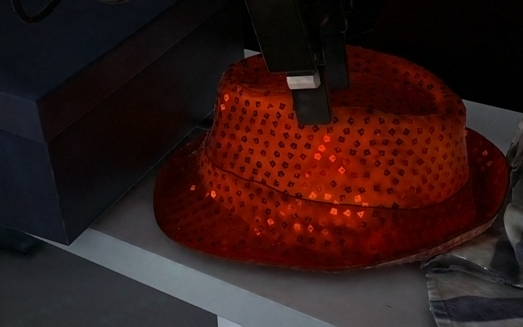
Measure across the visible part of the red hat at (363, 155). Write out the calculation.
Real span ≈ 25.9 cm
Edge pixels: (156, 177), (492, 143)
Span in the image = √((492 - 156)² + (177 - 143)²) = 338 px
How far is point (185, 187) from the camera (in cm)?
62.8
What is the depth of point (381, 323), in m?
0.516
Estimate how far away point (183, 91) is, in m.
0.689
